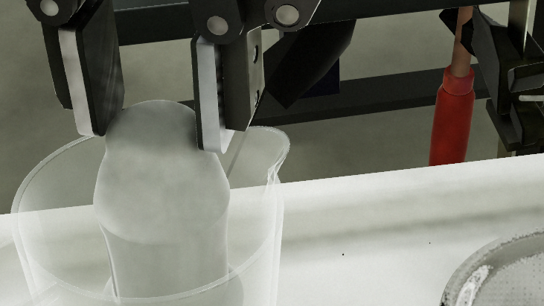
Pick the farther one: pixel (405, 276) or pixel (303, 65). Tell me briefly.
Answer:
Looking at pixel (405, 276) and pixel (303, 65), the one further back is pixel (303, 65).
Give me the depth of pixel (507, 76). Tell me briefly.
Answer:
The camera sees pixel (507, 76) at a depth of 49.6 centimetres.
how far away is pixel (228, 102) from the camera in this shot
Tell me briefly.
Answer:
Along the camera's viewing axis, pixel (228, 102) is 28.5 centimetres out.
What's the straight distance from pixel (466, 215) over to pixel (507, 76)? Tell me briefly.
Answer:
Going straight from pixel (466, 215) to pixel (507, 76) covers 9.1 centimetres.
